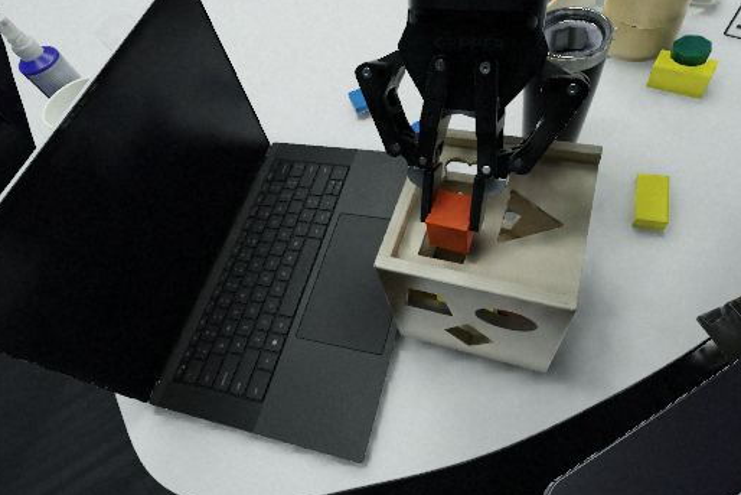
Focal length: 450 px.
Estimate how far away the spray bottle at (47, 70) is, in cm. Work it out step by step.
Actual span: about 5.0 cm
Edge pixels: (33, 84), (63, 57)
Span in pixels = sqrt((63 - 33)^2 + (84 - 57)^2) = 40 px
Depth = focal length * actual span / span in pixels = 450 * 5.0 / 40 = 56.2 cm
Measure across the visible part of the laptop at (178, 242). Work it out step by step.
Actual span: about 32.8 cm
Edge pixels: (43, 138), (380, 397)
Span in pixels = sqrt((380 - 43)^2 + (397 - 138)^2) = 425 px
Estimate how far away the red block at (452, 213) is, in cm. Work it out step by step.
Actual span: about 3.9 cm
Edge pixels: (444, 248), (457, 193)
Span in pixels = sqrt((457 - 444)^2 + (248 - 193)^2) = 57 px
Depth = focal length * actual span / span in pixels = 450 * 3.9 / 57 = 30.8 cm
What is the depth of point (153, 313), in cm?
43.8
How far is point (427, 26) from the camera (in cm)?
25.0
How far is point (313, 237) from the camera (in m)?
0.505
